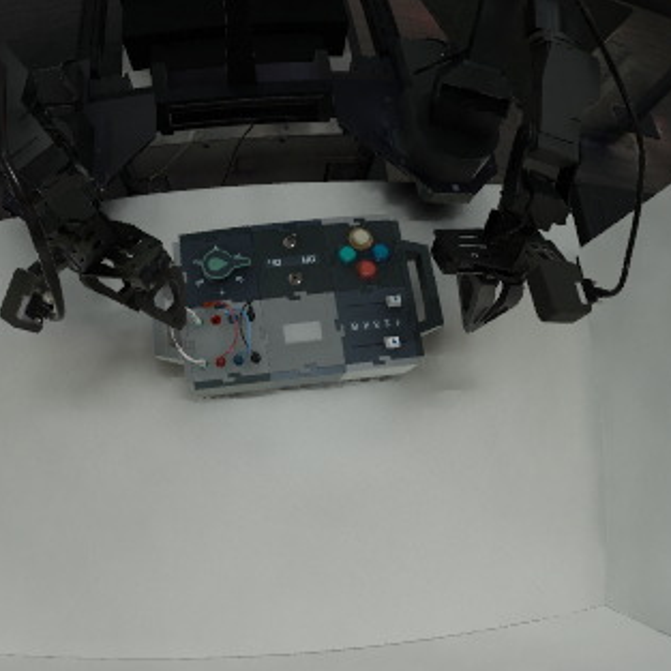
### Could you check which is nearer to the camera, pixel <116, 434> or pixel <290, 172>?
pixel <116, 434>

### At what distance from the camera does pixel <459, 614> appear in inches? No need to be exact. Write numbers in words.
twenty-nine inches

### How far apart, point to point, are pixel <262, 204> and pixel <459, 614> in inches? No need to be exact. Write numbers in words.
twenty-eight inches

### Can you estimate how far pixel <290, 172> is from pixel <170, 78> in inches? No need to be exact. Write numbers in words.
fourteen inches

